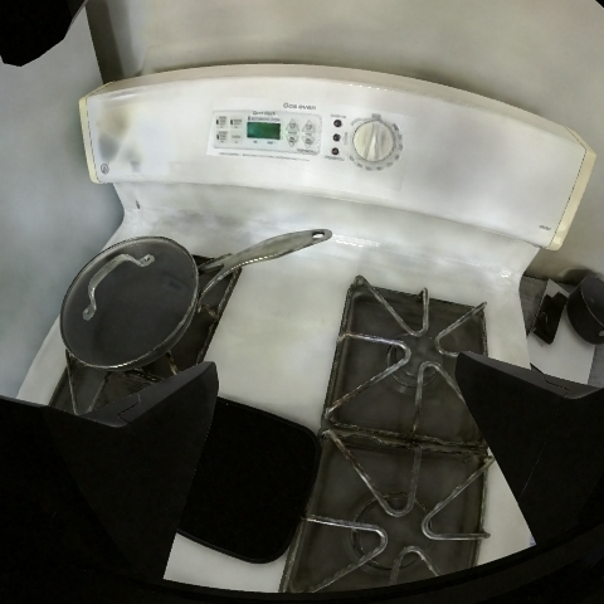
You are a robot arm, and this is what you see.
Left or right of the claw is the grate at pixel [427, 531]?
Right.
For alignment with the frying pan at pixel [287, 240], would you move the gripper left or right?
Left.
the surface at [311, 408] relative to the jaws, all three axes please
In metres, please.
Left 0.006m, down 0.174m, forward 0.230m.
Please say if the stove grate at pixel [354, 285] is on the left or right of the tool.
Right.
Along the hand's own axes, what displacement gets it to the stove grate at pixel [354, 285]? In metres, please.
Right 0.061m, down 0.051m, forward 0.364m.
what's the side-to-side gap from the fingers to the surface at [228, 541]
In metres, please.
Left 0.101m.
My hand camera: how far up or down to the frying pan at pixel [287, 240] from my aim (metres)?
Up 0.021m.
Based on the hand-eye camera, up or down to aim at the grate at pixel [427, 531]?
Down.
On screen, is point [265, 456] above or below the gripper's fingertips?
Below.
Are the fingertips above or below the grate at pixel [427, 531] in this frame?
Above.
